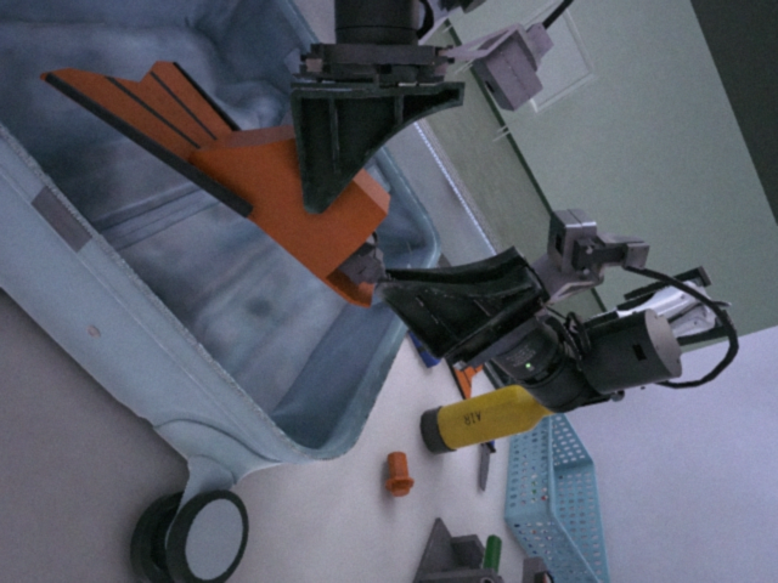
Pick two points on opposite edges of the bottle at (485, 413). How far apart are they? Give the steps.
Physical size ~ 5.9 cm
Opposite edges: (480, 394), (493, 440)
Size in pixels = sqrt((493 - 480)**2 + (440 - 394)**2) = 48 px
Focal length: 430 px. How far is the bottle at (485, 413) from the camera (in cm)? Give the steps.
Depth = focal length * physical size / size in pixels = 430 * 5.9 / 48 = 52.9 cm
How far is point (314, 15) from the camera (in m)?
0.904
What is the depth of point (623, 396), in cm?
37.2
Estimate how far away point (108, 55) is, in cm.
40.0
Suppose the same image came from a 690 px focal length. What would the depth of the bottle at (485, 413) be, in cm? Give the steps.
Depth = focal length * physical size / size in pixels = 690 * 5.9 / 48 = 84.8 cm
